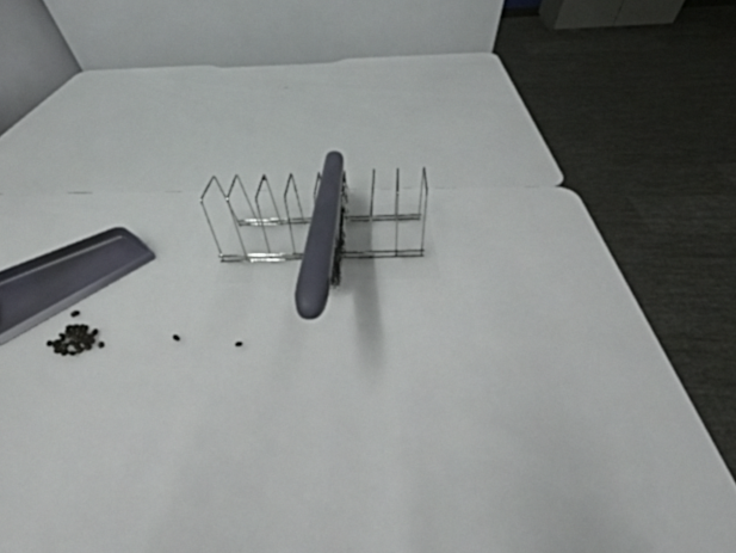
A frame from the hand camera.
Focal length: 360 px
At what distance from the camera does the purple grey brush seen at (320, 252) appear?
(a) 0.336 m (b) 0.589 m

a

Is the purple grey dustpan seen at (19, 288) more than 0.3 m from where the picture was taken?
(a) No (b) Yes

b

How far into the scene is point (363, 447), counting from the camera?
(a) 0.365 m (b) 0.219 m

a

